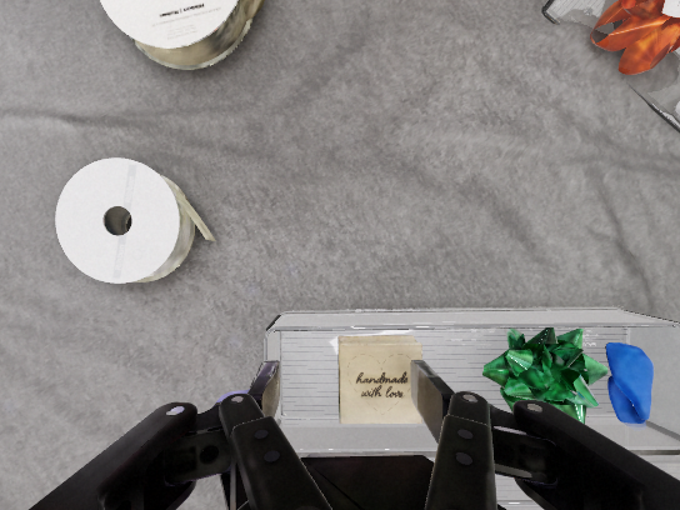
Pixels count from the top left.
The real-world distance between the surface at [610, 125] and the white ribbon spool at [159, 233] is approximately 32.6 centimetres.
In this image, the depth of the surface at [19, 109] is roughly 18.2 centimetres.
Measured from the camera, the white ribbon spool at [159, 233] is 16.5 centimetres away.
